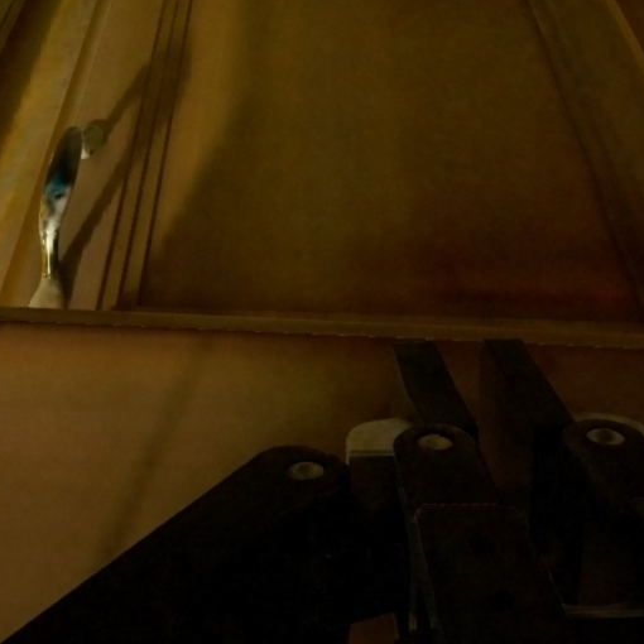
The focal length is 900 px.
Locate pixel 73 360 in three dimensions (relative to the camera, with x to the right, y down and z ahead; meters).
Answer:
(-0.056, 0.009, 0.204)

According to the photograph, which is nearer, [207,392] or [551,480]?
[551,480]

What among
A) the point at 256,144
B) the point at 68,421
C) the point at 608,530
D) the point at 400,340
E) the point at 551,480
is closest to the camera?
the point at 608,530

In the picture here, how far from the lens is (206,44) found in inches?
19.15

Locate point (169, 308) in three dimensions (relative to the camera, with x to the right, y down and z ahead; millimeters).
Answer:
(-59, -5, 348)

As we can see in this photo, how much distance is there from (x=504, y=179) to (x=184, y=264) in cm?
15.6

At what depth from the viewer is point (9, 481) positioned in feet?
0.595

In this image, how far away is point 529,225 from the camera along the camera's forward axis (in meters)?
0.400

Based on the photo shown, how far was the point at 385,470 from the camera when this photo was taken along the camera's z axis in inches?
5.14

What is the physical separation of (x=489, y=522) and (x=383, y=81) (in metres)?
0.400

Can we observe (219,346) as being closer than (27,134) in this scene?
Yes

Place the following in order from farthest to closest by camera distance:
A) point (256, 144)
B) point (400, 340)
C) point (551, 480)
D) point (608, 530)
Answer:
1. point (256, 144)
2. point (400, 340)
3. point (551, 480)
4. point (608, 530)

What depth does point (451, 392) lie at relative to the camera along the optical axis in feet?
0.488

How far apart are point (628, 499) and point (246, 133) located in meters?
0.348

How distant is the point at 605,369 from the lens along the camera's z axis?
216mm

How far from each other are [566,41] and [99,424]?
399 mm

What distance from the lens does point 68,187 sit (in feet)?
1.129

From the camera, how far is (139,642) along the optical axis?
90 millimetres

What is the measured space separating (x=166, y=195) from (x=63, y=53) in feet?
0.508

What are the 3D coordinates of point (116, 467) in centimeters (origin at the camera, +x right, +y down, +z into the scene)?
(-4.2, 3.0, 18.6)

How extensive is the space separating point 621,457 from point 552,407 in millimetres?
21

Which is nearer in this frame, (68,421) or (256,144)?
(68,421)

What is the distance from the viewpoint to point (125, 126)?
41.5 centimetres
